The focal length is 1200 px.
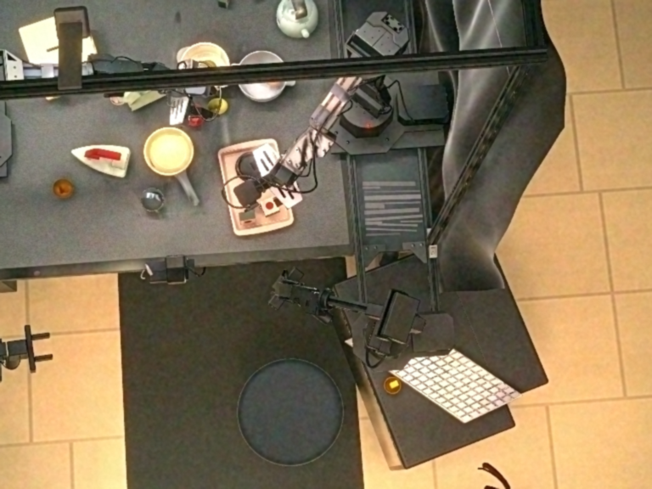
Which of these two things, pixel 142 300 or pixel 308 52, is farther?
pixel 142 300

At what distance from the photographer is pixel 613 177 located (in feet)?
11.915

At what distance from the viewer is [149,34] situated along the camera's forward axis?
288.9cm

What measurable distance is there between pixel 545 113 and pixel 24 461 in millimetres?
2281

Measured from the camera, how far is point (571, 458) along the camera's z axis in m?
3.465

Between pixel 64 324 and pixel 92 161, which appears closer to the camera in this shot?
pixel 92 161

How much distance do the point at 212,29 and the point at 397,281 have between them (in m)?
0.780

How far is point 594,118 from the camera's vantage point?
366.6cm

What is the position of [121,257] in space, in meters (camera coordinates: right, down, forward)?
(-0.475, 0.031, 2.782)

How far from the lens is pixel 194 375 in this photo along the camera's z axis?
11.447ft

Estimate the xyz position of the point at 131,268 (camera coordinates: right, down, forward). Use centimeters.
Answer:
(-45.2, 5.6, 277.8)

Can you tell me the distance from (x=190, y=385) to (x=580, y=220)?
126.1 cm

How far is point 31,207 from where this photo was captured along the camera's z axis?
2800 millimetres

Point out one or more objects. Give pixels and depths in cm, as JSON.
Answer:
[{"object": "cream toy pan", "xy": [166, 143], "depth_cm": 283.4}, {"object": "keyboard", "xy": [462, 401], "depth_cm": 296.9}, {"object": "pale rounded container", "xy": [306, 15], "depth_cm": 281.9}]

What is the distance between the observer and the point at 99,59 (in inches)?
98.89

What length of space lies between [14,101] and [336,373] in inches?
48.71

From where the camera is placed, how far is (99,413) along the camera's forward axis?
11.361 feet

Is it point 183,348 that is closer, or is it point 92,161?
point 92,161
